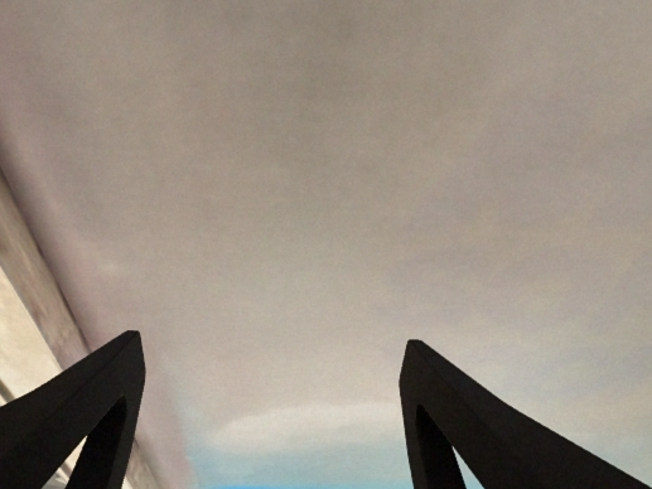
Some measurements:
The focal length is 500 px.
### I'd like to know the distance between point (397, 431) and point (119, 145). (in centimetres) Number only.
22.4

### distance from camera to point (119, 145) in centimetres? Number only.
14.5

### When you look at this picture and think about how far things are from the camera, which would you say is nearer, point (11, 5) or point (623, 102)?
point (11, 5)

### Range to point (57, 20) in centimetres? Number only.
12.0

